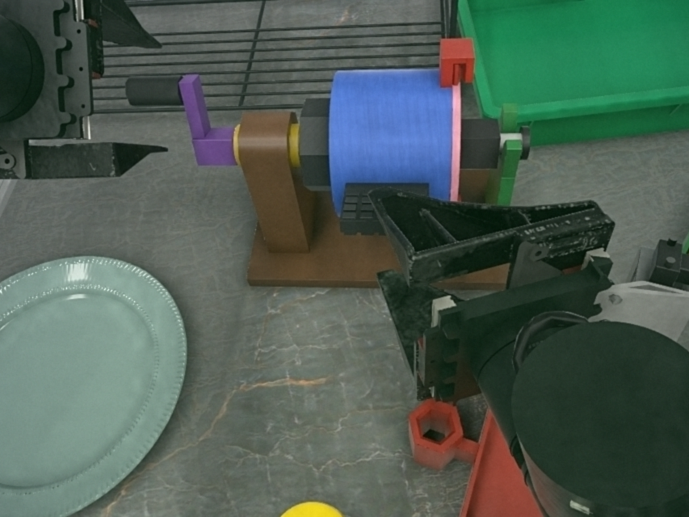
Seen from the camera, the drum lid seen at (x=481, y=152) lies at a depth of 0.405 metres.
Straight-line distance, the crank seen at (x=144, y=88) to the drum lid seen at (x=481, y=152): 0.243 metres.
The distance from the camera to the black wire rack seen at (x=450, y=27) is 0.497 metres.
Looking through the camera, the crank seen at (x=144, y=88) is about 0.410 metres away.
